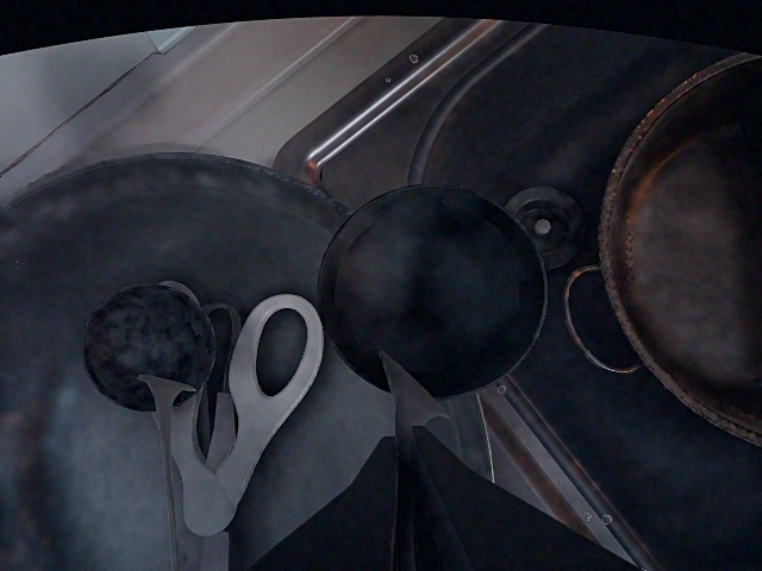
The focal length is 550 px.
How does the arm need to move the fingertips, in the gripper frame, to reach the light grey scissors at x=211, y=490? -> left 8.9 centimetres, down 11.0 centimetres, forward 11.9 centimetres
